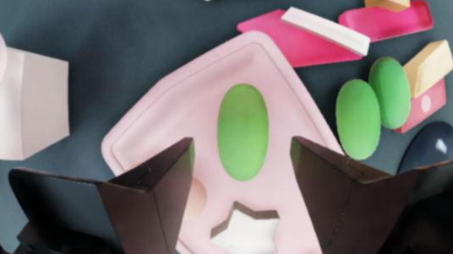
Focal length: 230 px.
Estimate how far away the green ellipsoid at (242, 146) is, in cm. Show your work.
Physical size ≈ 6.0 cm
Edge pixels: (242, 83), (242, 181)
Size in pixels = 181 − 83 = 98 px
Distance from the camera = focal length × physical size ÷ size in pixels = 230 × 6.0 ÷ 98 = 14.1 cm
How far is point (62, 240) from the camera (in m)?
0.035
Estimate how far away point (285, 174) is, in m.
0.157
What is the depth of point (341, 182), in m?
0.063
